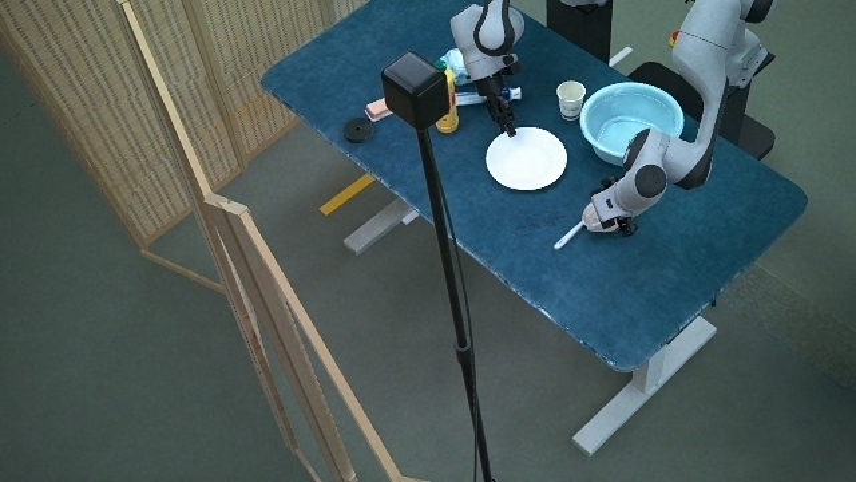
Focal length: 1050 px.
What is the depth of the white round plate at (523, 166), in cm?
270.9
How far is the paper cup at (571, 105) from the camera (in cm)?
279.1
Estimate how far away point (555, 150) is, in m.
2.732
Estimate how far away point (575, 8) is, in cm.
307.0
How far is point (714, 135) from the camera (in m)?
2.264
